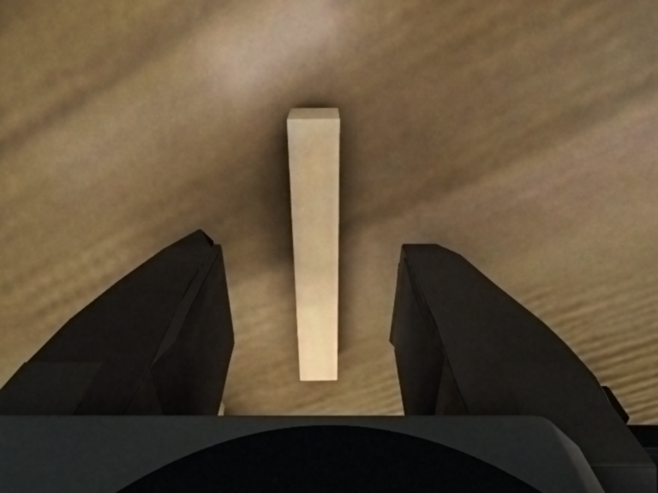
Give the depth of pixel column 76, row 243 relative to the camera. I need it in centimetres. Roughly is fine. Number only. 10
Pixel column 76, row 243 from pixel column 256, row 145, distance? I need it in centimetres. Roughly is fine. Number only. 5
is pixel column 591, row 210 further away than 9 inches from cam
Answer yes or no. No.
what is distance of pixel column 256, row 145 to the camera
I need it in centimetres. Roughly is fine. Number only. 9
